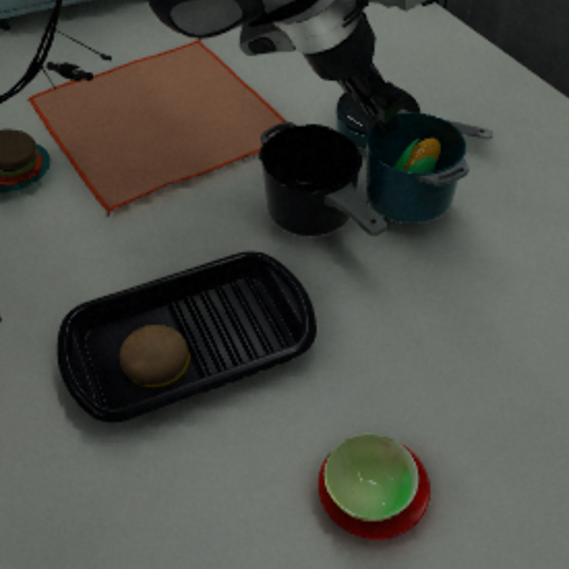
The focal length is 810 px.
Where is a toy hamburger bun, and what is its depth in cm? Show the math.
Location: (156, 365)
Edge pixels: (120, 354), (188, 354)
Apparent span = 188 - 120 = 68 px
True span ~ 6.7 cm
Distance from the camera = focal length * true span / apparent span = 810 * 6.7 / 68 = 79.8 cm
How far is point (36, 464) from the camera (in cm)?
74.0
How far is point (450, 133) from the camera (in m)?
0.952
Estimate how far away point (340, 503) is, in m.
0.693
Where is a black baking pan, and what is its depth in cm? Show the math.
Location: (241, 317)
Edge pixels: (62, 375), (308, 293)
Apparent span = sqrt((308 - 62)**2 + (375 - 293)**2) = 259 px
True span ~ 25.7 cm
Distance from the camera = focal length * true span / apparent span = 810 * 25.7 / 259 = 80.4 cm
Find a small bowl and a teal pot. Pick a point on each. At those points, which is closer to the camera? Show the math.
Small bowl: at (369, 466), depth ~ 73.1 cm
Teal pot: at (418, 201), depth ~ 91.2 cm
Depths: 73.1 < 91.2
Answer: small bowl
